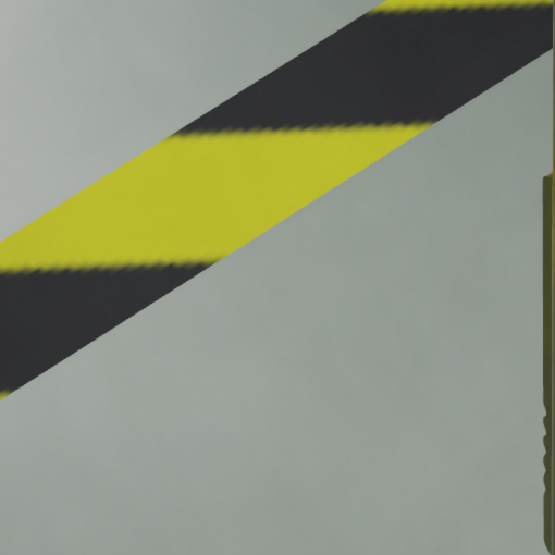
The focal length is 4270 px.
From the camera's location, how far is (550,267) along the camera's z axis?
0.70 m

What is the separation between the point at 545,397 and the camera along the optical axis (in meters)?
0.74

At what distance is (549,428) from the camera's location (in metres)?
0.75

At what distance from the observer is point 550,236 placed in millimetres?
691

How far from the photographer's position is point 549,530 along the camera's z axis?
790 mm

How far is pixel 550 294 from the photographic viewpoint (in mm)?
708
